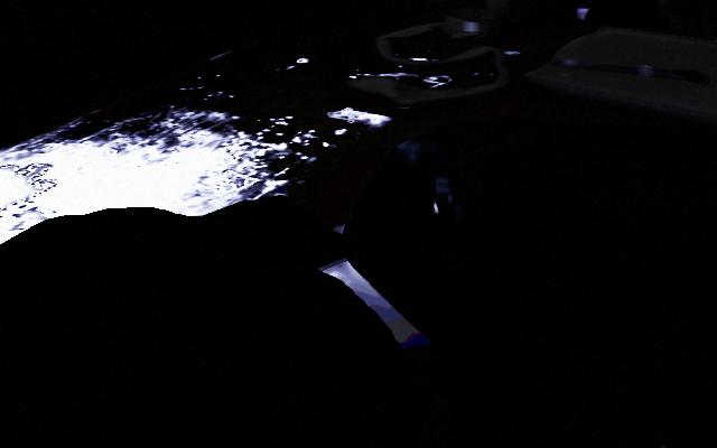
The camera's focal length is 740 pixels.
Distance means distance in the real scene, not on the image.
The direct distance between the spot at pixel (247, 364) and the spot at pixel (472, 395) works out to 139 millimetres.
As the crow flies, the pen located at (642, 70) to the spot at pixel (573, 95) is 93 millimetres.
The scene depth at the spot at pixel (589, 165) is 436 millimetres.
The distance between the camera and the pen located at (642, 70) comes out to 930 millimetres.
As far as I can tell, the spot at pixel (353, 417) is 425 millimetres from the camera.
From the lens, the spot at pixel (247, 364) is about 457 millimetres away.
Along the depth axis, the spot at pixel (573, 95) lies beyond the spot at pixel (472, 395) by 517 millimetres.
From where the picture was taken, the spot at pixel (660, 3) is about 1138 millimetres away.
